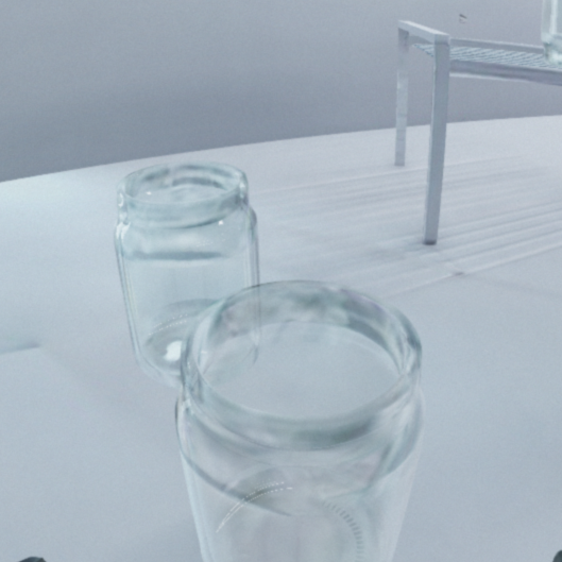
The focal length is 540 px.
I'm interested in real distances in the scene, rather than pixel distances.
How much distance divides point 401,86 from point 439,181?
0.727 feet

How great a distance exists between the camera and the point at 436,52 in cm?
36.8

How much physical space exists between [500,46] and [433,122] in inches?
9.77

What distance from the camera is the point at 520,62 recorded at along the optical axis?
43.9cm

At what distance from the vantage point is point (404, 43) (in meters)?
0.560

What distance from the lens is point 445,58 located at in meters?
0.369

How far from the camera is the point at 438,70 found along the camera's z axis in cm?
37.4

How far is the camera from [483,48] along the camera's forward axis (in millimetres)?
546

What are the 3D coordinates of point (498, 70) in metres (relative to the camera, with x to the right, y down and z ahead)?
(0.170, -0.161, 0.370)

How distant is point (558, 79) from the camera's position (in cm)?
36.7

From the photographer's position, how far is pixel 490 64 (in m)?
0.368

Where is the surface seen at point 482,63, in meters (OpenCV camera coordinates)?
(0.157, -0.165, 0.369)
